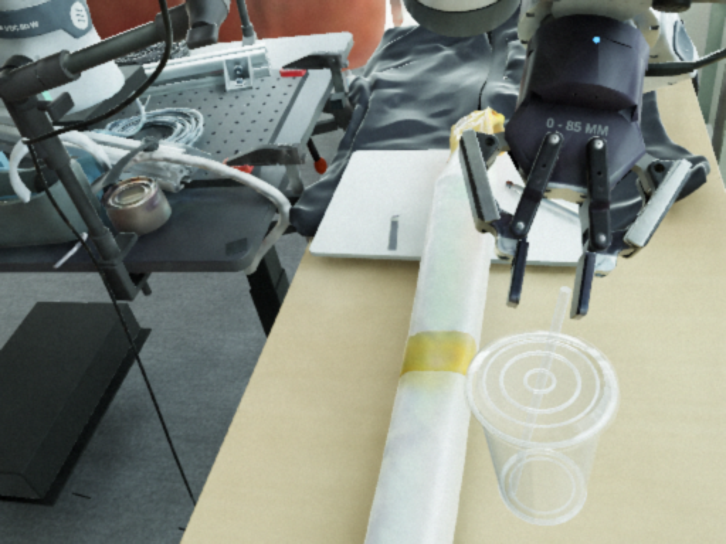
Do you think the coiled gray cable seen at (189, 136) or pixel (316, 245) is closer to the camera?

Pixel (316, 245).

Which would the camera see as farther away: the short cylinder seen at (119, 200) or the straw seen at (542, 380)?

The short cylinder.

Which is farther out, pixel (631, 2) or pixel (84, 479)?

Pixel (84, 479).

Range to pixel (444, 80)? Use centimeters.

About 101.0 cm.

